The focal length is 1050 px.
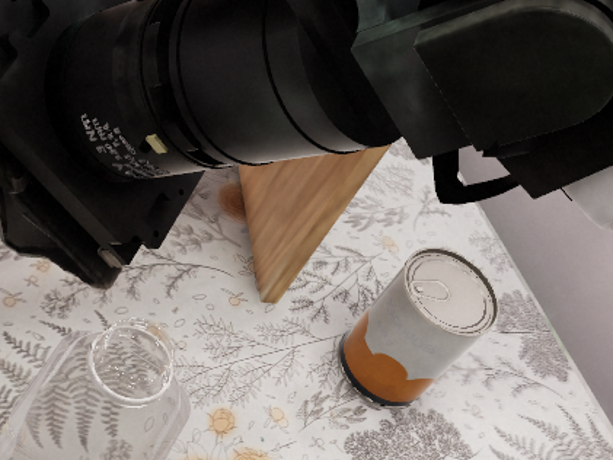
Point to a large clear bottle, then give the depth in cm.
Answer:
(115, 417), 47.4 cm

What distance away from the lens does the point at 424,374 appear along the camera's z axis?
0.782 meters

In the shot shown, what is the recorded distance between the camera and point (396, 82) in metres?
0.245

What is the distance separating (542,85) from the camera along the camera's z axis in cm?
22.8

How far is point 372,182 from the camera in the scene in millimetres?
969

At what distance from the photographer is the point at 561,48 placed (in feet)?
0.726

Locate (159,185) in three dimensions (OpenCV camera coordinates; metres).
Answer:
(-0.051, -0.015, 0.362)

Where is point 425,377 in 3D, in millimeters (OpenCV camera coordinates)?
(86, 108, 786)

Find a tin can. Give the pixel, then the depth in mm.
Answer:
(401, 328), 758 mm

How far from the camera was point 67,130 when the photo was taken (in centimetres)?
32.4

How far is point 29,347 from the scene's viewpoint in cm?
71.7

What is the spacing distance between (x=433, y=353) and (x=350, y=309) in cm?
12.0

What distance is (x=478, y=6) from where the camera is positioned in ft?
0.743

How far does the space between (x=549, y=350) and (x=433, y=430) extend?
16.1 centimetres
